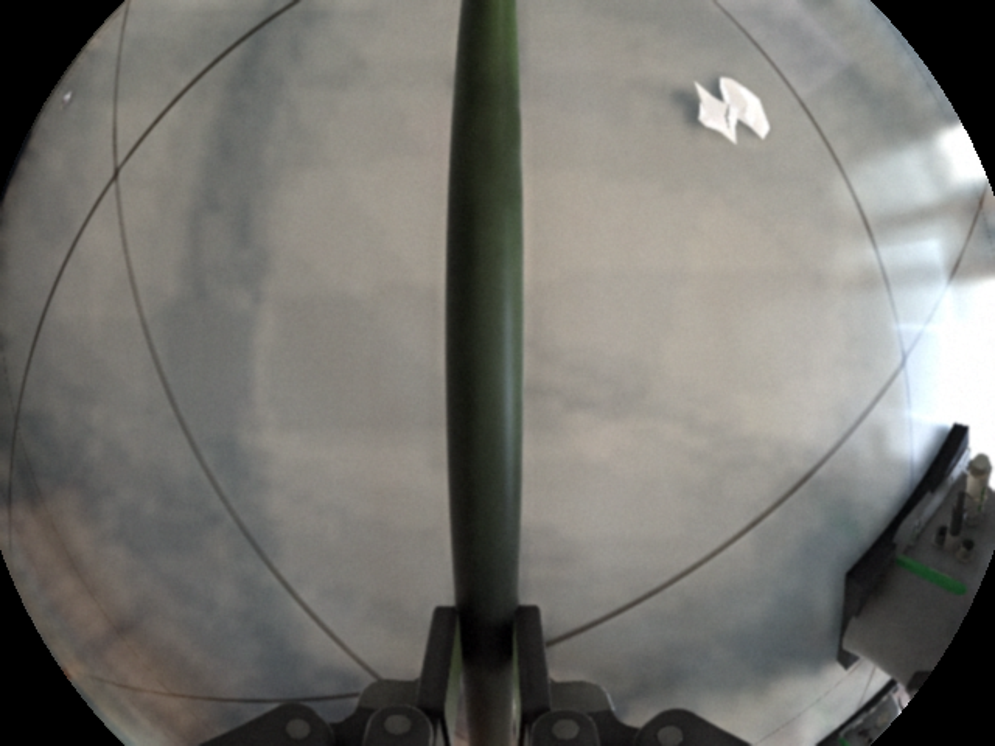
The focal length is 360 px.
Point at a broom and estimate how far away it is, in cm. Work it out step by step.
Pixel: (496, 504)
Opposite edges: (444, 373), (523, 373)
Size in the image = 523 − 444 = 79 px
Actual size ≈ 1.7 cm
Depth = focal length × actual size ÷ size in the image = 360 × 1.7 ÷ 79 = 7.7 cm
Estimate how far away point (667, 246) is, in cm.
13.3
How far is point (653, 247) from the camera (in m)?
0.133
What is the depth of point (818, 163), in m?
0.124
